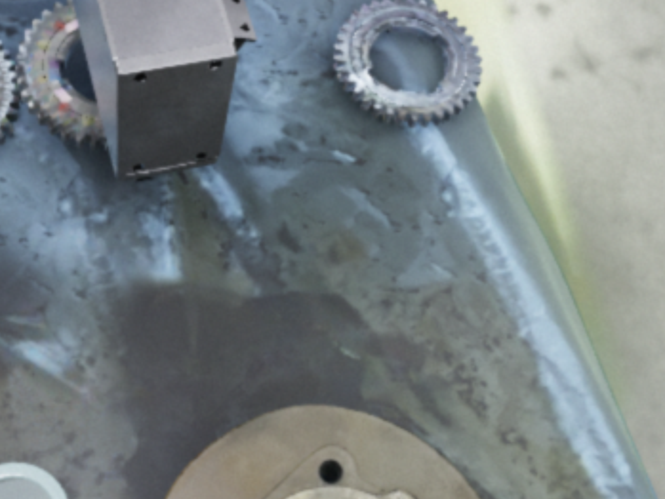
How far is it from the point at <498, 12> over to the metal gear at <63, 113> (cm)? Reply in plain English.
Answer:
The point at <498, 12> and the metal gear at <63, 113> are 112 centimeters apart.
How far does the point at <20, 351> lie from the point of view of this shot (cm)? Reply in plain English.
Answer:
In camera coordinates, the point at <20, 351> has a depth of 49 centimeters.
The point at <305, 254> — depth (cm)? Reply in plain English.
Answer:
The estimated depth of the point at <305, 254> from the camera is 53 centimeters.
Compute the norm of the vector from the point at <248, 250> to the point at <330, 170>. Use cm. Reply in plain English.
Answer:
The Euclidean distance from the point at <248, 250> to the point at <330, 170> measures 7 centimeters.
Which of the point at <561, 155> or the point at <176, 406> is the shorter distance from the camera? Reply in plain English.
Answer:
Of the point at <561, 155> and the point at <176, 406>, the one in front from the camera's view is the point at <176, 406>.
